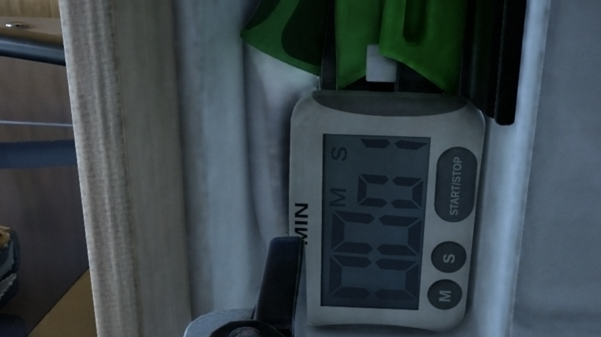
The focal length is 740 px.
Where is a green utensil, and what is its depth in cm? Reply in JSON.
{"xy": [408, 27], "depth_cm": 22.6}
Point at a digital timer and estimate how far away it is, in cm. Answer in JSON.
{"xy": [419, 186], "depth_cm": 23.8}
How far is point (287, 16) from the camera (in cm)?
22.9
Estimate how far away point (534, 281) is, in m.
0.26
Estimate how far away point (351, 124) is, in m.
0.23
